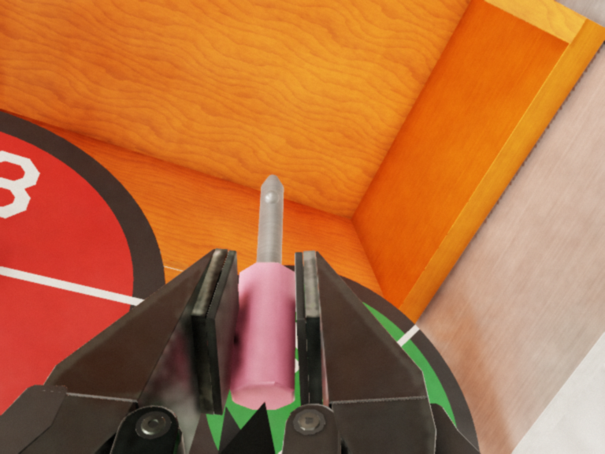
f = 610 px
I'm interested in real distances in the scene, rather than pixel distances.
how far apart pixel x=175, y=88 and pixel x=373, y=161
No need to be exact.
0.15m
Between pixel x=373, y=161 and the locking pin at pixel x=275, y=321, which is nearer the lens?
the locking pin at pixel x=275, y=321
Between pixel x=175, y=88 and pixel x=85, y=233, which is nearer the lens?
pixel x=85, y=233
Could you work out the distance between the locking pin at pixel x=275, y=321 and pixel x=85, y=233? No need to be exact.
0.10m
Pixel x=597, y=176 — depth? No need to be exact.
0.28m
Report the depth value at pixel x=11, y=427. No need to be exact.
0.08m
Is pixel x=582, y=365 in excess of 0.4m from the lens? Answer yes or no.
no
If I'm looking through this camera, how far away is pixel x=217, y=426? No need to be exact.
0.22m
